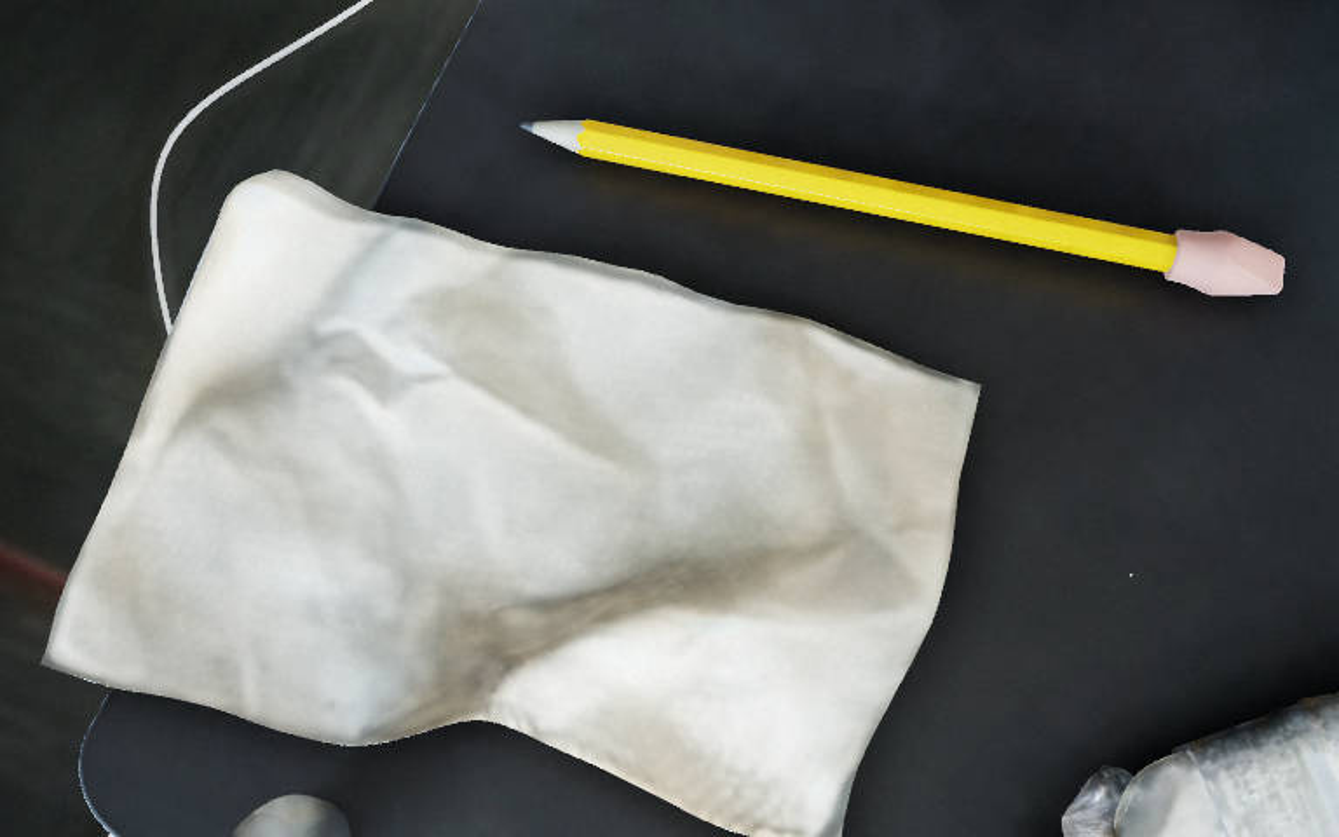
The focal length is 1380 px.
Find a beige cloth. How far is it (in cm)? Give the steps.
Location: (576, 424)
Opposite edges: (139, 412), (927, 632)
Size in the image = √((927 − 139)² + (632 − 412)²) = 818 px
Real size ≈ 16.2 cm
Depth = focal length × real size ÷ size in the image = 1380 × 16.2 ÷ 818 = 27.3 cm
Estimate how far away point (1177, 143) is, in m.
0.308
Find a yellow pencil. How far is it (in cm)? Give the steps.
Location: (1203, 258)
Opposite edges: (568, 149), (1282, 274)
Size in the image = √((1282 − 568)² + (274 − 149)²) = 725 px
Real size ≈ 15.3 cm
Depth = focal length × real size ÷ size in the image = 1380 × 15.3 ÷ 725 = 29.1 cm
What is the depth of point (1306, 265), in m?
0.300
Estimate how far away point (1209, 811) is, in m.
0.257
